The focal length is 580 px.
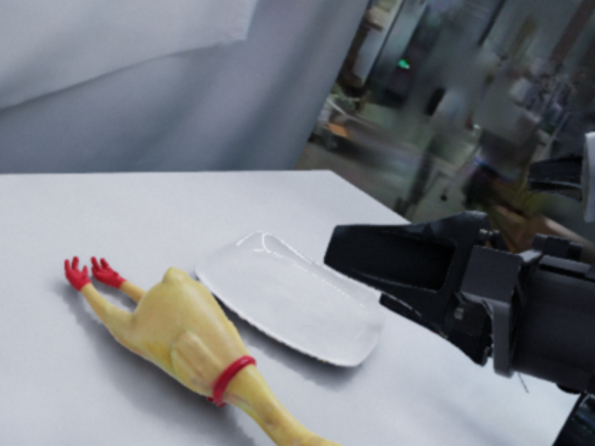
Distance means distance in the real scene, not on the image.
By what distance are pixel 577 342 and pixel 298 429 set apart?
0.911 feet

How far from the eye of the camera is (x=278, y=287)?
30.06 inches

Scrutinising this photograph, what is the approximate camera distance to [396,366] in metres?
0.72

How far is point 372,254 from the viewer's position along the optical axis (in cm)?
27.6

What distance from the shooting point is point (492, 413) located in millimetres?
717

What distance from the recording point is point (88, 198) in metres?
0.77

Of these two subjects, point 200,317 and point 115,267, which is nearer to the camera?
point 200,317

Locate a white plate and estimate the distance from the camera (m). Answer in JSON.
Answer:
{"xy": [293, 317], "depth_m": 0.710}

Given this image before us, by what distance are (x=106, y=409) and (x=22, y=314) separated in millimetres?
132

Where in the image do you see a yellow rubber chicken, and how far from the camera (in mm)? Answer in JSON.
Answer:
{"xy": [185, 306], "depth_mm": 512}

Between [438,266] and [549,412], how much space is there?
0.64m

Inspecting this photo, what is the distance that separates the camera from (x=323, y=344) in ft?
2.24

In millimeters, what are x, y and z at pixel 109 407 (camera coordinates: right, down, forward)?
(-156, 154, 468)

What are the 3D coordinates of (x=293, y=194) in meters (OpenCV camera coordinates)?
(-0.009, -0.056, 1.143)

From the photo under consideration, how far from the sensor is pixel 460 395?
725 millimetres

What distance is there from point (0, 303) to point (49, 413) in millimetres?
140

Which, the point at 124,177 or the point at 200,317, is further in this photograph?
the point at 124,177

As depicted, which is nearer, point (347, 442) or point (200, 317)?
point (200, 317)

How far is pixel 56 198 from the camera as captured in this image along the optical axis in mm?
738
